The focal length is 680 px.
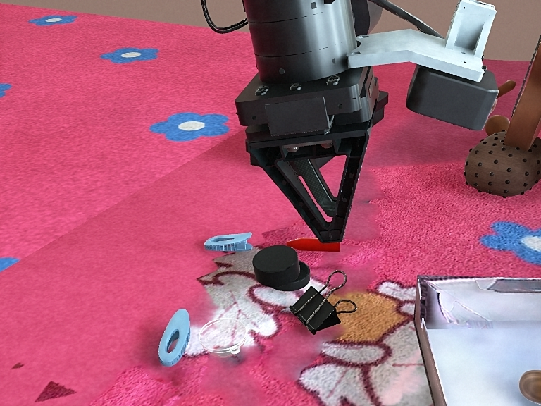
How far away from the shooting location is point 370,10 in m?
0.61

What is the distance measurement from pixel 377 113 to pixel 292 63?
0.40 meters

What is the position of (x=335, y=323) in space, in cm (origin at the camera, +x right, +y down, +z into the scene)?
(4.1, 7.6, 42.8)

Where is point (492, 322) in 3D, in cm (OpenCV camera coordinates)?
(13.9, 7.5, 42.5)

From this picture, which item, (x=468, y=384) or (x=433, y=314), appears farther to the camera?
(x=433, y=314)

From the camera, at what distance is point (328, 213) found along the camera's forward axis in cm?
44.0

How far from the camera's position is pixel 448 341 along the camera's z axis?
1.344ft

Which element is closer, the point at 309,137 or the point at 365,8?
the point at 309,137

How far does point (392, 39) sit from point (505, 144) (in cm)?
25.2

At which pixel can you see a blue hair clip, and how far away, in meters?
(240,240), 0.507 meters

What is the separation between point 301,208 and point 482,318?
136mm

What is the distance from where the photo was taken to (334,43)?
1.166ft

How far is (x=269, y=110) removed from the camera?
34.6 cm

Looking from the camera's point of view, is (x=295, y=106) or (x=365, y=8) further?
(x=365, y=8)

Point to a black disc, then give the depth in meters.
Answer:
(270, 265), 0.457 meters

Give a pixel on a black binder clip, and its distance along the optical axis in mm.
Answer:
(321, 309), 427 mm

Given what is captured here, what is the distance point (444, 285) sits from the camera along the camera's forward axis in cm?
41.7

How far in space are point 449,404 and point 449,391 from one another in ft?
0.03

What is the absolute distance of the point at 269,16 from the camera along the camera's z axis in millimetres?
350

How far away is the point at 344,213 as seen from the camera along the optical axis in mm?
399
